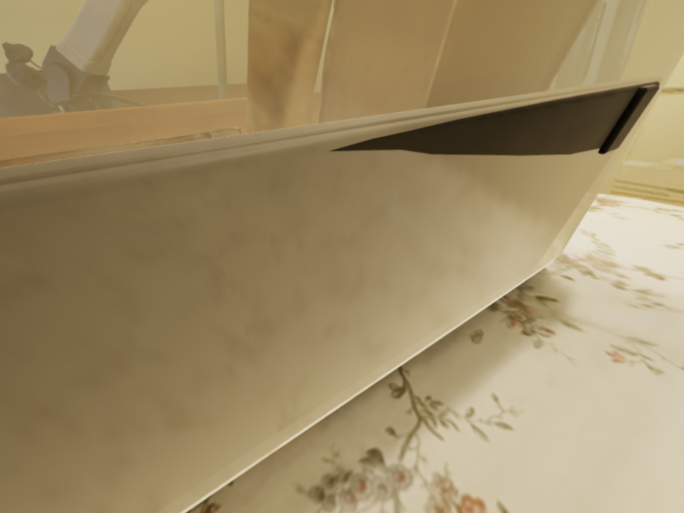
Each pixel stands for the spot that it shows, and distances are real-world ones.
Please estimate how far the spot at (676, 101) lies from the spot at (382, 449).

1.513 m.

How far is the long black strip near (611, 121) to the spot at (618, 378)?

0.123 m.

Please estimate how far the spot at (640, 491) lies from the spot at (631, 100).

0.157 m.

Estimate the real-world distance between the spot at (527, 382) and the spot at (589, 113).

0.123 m.

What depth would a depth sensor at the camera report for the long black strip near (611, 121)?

0.123 m.

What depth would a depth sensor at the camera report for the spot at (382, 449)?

0.116 m.

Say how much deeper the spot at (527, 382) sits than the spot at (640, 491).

0.038 m.

